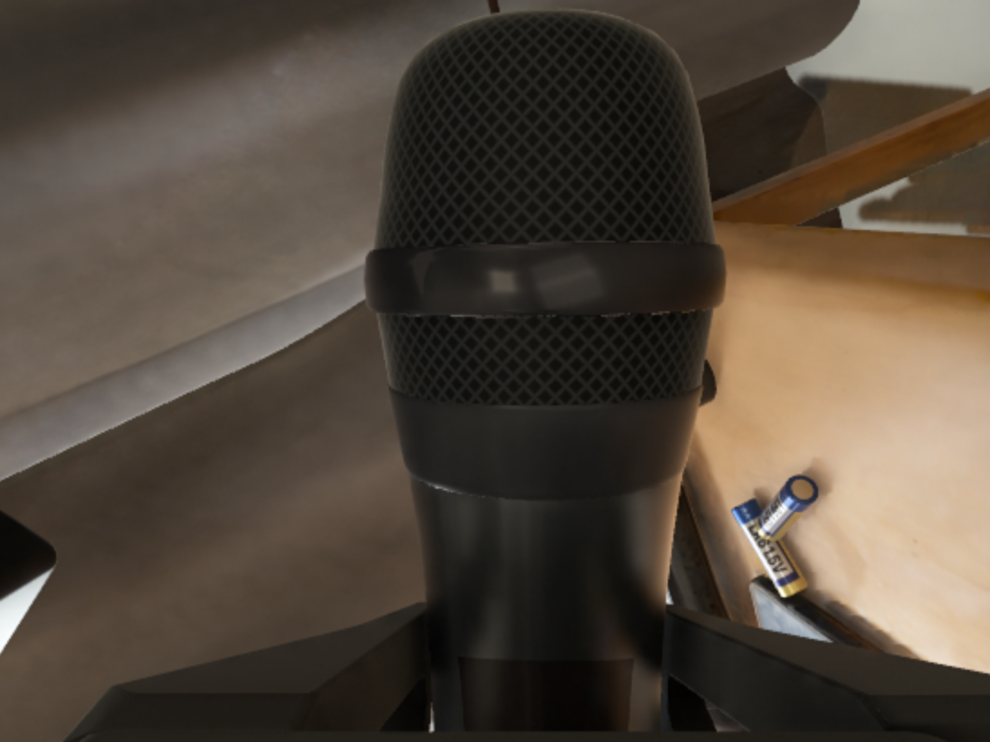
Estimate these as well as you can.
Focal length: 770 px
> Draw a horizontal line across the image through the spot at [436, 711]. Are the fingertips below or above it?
Above.
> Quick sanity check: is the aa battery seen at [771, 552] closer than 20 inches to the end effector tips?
Yes.
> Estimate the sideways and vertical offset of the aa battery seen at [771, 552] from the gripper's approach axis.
Right 5.1 inches; down 3.5 inches.
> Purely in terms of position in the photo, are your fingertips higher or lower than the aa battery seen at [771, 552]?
Lower.
